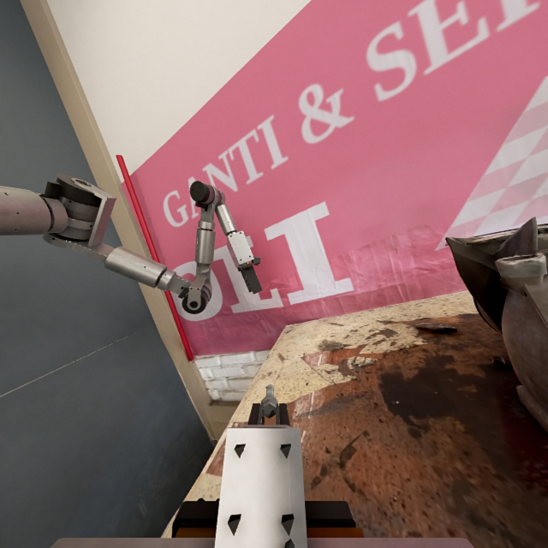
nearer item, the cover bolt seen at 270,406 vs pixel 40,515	cover bolt seen at 270,406
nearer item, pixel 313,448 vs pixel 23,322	pixel 313,448
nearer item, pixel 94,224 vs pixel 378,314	pixel 94,224
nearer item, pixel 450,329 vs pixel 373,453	pixel 373,453
